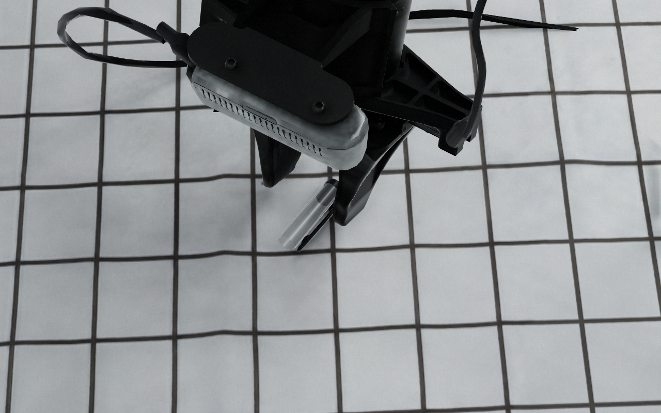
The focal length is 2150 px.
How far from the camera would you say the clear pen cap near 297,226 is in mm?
1053 millimeters
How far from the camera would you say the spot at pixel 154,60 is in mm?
1133 millimeters
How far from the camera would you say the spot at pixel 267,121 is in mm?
921 millimeters
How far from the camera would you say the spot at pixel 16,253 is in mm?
1059 millimeters
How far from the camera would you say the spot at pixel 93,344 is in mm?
1027 millimeters
